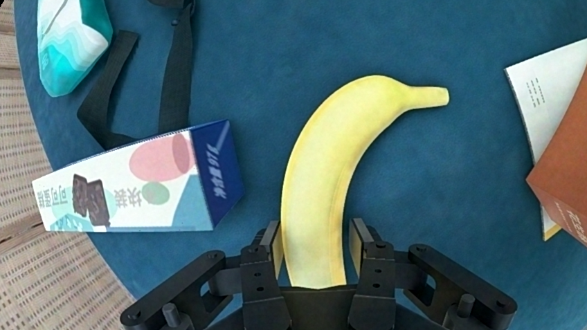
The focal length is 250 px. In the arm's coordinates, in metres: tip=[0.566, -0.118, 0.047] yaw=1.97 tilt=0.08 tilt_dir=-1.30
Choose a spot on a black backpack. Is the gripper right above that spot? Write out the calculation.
Black backpack: pixel (175, 114)
Where the gripper would land: (318, 228)
Error right in the image ≈ -0.098 m
Error up in the image ≈ 0.084 m
Image right, in the arm's axes = (cos(yaw), sin(yaw)) = (cos(1.97), sin(1.97)) = (-0.389, 0.921)
Image up, in the arm's axes = (-sin(yaw), cos(yaw)) = (-0.921, -0.389)
Move = error right · image right + error up · image up = -0.098 · (-0.389, 0.921) + 0.084 · (-0.921, -0.389) = (-0.039, -0.123) m
Target = tip + move = (0.566, -0.118) + (-0.039, -0.123) = (0.527, -0.241) m
Distance to move = √((-0.039)² + (-0.123)²) = 0.129 m
Lined up (within 0.02 m)? 0.129 ≥ 0.02, so no
